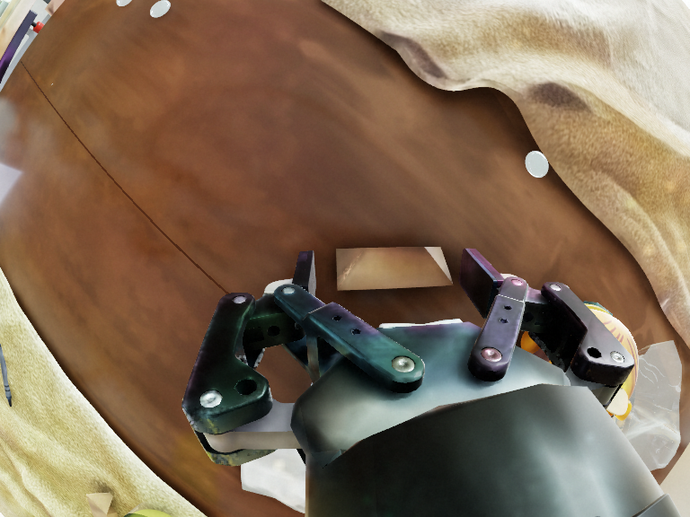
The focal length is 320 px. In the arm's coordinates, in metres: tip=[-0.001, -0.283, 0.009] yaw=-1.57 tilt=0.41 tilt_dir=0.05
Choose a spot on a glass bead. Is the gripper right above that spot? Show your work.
Glass bead: at (533, 164)
Going straight down, the gripper lands at: (385, 257)
Error right in the image ≈ 0.102 m
Error up in the image ≈ 0.059 m
Image right, in the arm's axes = (cos(yaw), sin(yaw)) = (cos(-1.57), sin(-1.57)) = (0.001, -1.000)
Image up, in the arm's axes = (-sin(yaw), cos(yaw)) = (1.000, 0.001)
Move = error right × image right + error up × image up = 0.102 × (0.001, -1.000) + 0.059 × (1.000, 0.001) = (0.059, -0.102) m
New position = tip + move = (-0.001, -0.283) + (0.059, -0.102) = (0.058, -0.385) m
Distance to move = √(0.059² + (-0.102)²) = 0.118 m
Lined up (within 0.02 m)? 0.118 ≥ 0.02, so no
